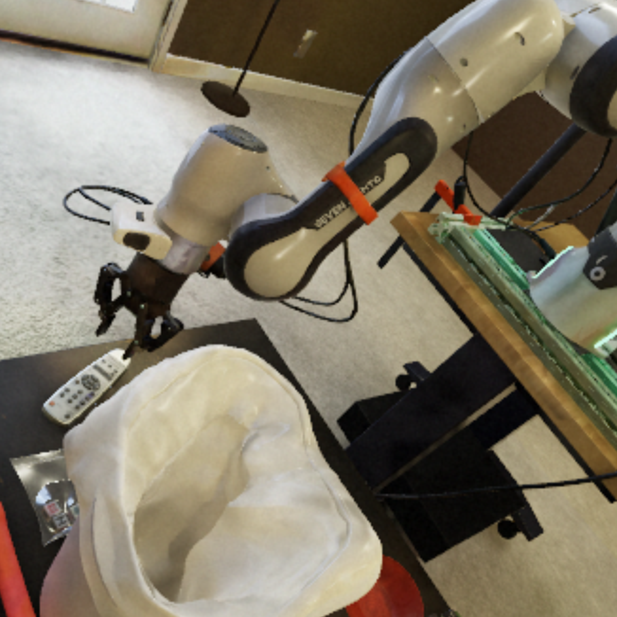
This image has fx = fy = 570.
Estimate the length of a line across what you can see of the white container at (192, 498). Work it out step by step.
Actual size ~ 22.4 cm
Opposite edges: (83, 568), (319, 450)
Size in pixels = sqrt((319 - 83)**2 + (568 - 450)**2) = 264 px
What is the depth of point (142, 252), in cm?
69.5
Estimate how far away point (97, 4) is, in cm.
221.1
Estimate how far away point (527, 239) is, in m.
1.14
